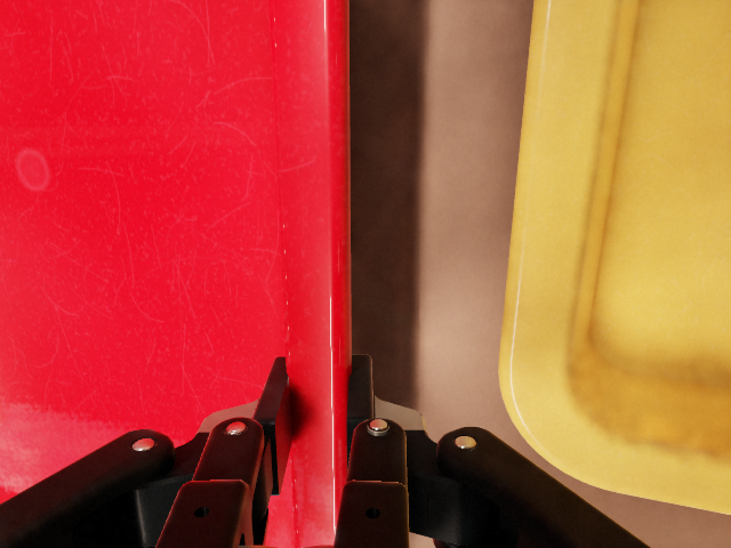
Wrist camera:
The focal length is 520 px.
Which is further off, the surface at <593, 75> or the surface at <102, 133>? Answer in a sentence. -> It would be the surface at <102, 133>.
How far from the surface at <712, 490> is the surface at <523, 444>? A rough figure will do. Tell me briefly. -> Roughly 2 inches.
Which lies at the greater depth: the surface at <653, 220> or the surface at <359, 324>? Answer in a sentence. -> My answer is the surface at <359, 324>.
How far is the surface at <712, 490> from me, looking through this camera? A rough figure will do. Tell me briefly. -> Estimated at 5 inches.
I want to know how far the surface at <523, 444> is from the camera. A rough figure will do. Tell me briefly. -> Approximately 7 inches.
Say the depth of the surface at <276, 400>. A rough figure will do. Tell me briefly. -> 5 inches from the camera.
